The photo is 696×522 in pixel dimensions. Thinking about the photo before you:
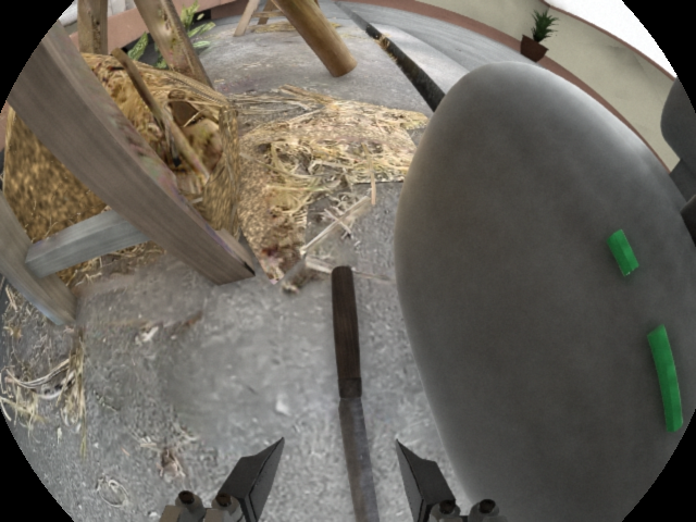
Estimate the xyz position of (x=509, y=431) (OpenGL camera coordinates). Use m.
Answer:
(0.079, -0.083, -0.090)

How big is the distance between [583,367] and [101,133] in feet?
0.88

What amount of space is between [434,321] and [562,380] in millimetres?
90

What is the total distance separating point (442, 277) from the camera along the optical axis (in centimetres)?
14.2

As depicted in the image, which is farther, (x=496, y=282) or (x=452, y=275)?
(x=452, y=275)

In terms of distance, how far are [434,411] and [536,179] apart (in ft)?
0.57

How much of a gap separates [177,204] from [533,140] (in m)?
0.23

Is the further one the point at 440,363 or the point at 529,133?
the point at 440,363

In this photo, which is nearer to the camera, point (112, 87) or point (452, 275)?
point (452, 275)

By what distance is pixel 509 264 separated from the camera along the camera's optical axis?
0.10m

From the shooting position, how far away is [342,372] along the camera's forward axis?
0.775 ft

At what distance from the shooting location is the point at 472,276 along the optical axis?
0.384ft

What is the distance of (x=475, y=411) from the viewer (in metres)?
0.12

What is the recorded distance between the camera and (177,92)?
17.9cm

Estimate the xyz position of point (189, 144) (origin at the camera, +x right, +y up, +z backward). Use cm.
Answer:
(-14.1, 10.4, -18.6)

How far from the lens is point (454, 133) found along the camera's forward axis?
0.437 feet

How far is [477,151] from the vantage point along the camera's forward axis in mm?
113
